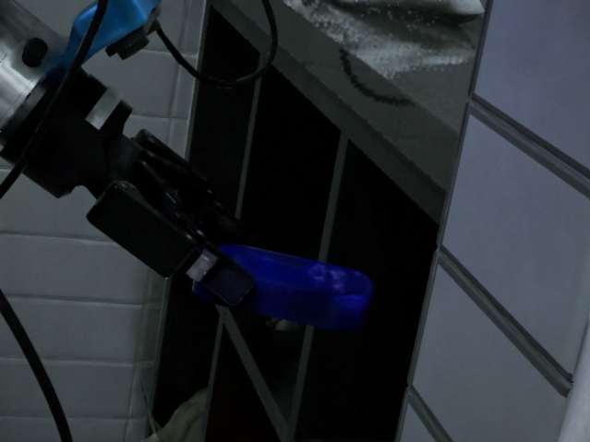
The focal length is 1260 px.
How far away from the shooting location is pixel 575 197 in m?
0.479

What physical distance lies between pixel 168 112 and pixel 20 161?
0.675 m

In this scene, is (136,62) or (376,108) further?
(136,62)

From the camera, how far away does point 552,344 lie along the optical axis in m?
0.489

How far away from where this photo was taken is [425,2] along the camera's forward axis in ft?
3.406

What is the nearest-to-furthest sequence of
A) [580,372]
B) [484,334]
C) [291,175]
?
[580,372] < [484,334] < [291,175]

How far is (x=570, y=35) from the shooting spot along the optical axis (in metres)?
0.493

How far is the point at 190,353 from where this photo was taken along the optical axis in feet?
4.786

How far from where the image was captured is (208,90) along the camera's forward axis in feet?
4.444

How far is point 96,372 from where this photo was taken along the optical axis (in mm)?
1462

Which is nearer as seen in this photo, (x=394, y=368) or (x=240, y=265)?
(x=240, y=265)

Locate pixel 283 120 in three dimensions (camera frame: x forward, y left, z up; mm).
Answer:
(1118, 10, 90)

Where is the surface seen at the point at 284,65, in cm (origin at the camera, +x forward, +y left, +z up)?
(103.1, 0.8, 12.7)

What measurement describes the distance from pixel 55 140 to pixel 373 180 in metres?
0.247

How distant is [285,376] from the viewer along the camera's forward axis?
1.038 m

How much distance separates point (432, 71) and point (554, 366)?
38.7 cm

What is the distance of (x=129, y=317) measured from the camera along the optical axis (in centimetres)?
145.0

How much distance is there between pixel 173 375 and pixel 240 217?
1.254ft

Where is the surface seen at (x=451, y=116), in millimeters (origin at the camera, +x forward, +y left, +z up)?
(715, -89, 59)

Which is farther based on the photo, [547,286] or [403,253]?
[403,253]

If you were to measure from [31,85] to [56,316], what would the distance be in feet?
2.430

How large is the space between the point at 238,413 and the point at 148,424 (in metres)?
0.310

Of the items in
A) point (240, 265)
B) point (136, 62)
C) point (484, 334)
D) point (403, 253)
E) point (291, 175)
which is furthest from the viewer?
point (136, 62)
